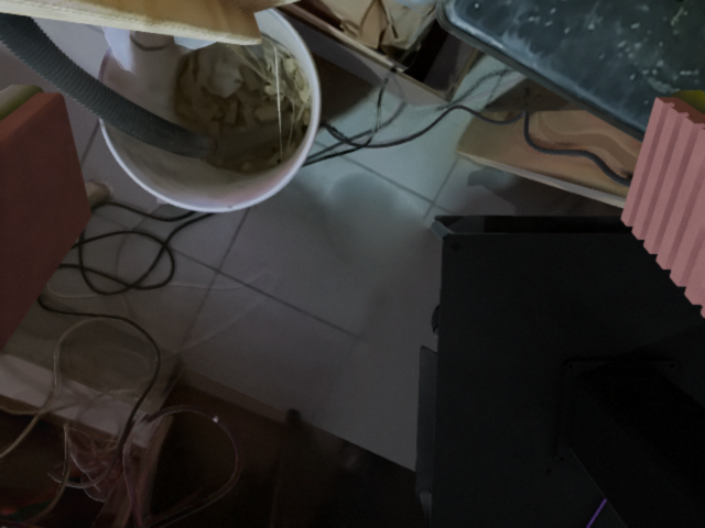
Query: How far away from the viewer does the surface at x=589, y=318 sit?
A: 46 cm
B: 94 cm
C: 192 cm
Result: B: 94 cm
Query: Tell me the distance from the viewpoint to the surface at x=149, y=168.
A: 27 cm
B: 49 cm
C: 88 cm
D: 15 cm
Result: C: 88 cm
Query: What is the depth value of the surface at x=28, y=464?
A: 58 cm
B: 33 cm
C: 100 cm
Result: C: 100 cm
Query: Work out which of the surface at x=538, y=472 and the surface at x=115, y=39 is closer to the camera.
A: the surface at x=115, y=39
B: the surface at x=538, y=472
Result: A: the surface at x=115, y=39
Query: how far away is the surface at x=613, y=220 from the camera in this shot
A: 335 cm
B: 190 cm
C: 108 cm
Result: C: 108 cm
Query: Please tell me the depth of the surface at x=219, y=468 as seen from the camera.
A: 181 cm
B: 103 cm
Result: B: 103 cm
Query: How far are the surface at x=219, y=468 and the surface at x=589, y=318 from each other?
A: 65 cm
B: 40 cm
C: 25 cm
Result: A: 65 cm
